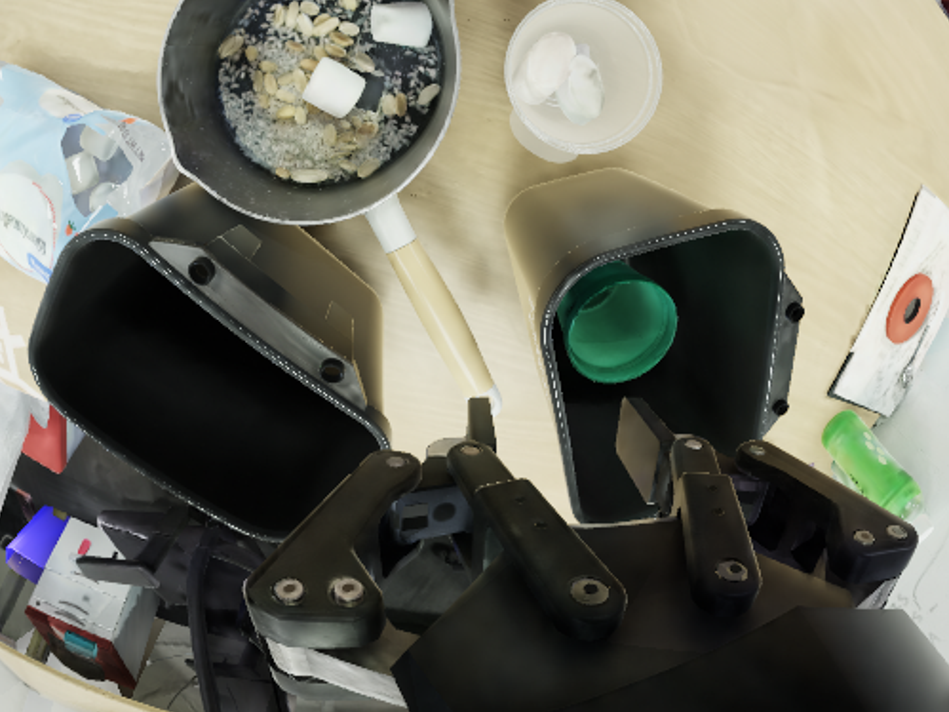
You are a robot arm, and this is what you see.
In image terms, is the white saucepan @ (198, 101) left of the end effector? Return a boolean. true
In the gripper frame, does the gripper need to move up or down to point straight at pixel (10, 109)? It's up.
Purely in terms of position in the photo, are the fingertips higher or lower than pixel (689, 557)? The fingertips are higher in the photo.
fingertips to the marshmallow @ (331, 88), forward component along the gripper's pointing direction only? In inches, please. That'd be 5.0 inches.
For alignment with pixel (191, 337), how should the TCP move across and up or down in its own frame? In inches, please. Shift 9.0 inches left and 0.4 inches down.
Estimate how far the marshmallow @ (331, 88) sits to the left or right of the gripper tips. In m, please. 0.110 meters left.
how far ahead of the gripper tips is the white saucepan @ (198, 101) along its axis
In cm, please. About 11.9 centimeters along the axis.
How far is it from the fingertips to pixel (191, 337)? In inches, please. Around 10.6 inches, I'd say.
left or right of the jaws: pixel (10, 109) Hmm, left.
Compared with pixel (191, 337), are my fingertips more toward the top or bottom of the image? The fingertips are nearer the bottom of the image than pixel (191, 337).
